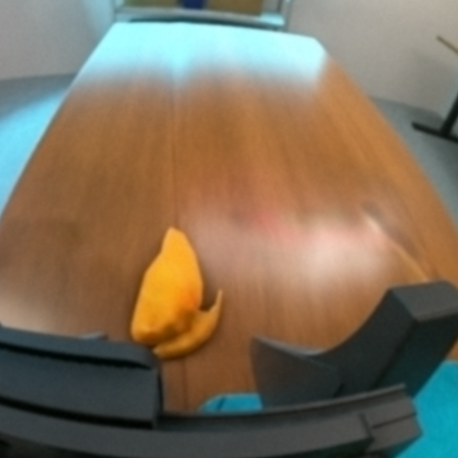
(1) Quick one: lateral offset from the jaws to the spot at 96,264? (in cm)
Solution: Left 6 cm.
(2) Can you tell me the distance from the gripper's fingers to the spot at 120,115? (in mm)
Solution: 279 mm.
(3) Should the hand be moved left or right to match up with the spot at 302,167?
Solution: Right.
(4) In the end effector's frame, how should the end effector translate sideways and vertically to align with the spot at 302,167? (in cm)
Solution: Right 12 cm, then up 3 cm.
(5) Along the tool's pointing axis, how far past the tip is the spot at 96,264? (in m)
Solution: 0.07 m.
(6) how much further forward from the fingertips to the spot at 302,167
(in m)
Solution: 0.19 m.
